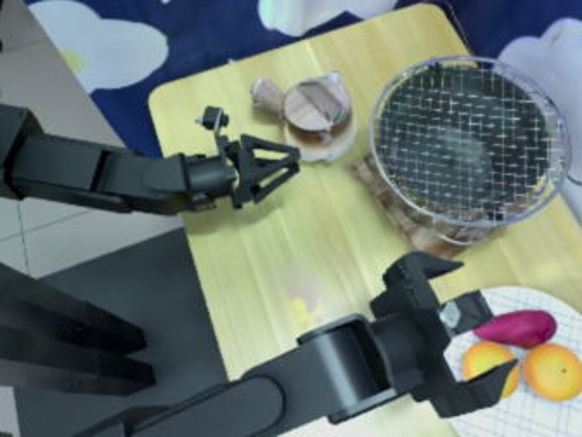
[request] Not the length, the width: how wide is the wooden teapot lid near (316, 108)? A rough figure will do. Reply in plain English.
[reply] Just about 10 centimeters.
